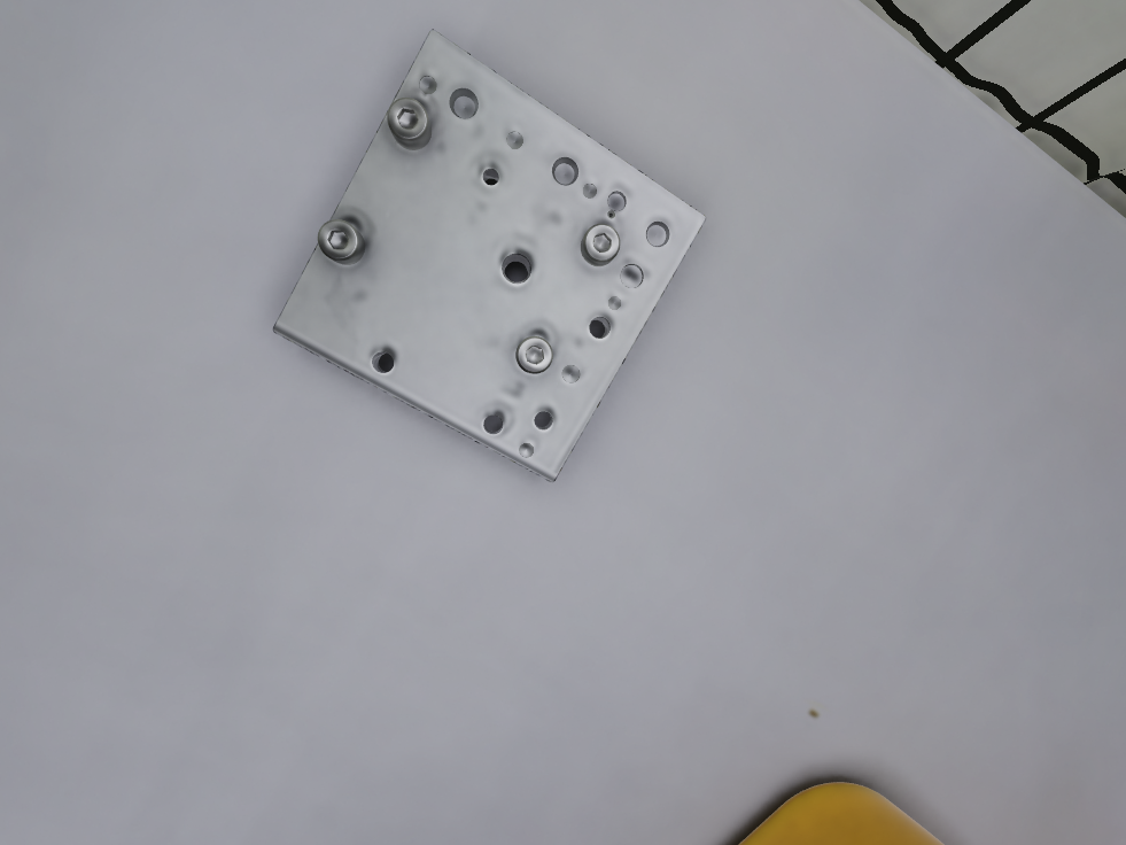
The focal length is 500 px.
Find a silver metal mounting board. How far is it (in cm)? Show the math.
Location: (414, 294)
Opposite edges: (351, 179), (637, 338)
Span in pixels = sqrt((637 - 351)^2 + (338 - 179)^2) = 327 px
Physical span: about 11.5 cm
Depth = focal length * physical span / span in pixels = 500 * 11.5 / 327 = 17.6 cm
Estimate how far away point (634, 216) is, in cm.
18.5
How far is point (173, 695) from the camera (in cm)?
22.4
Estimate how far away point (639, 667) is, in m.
0.249
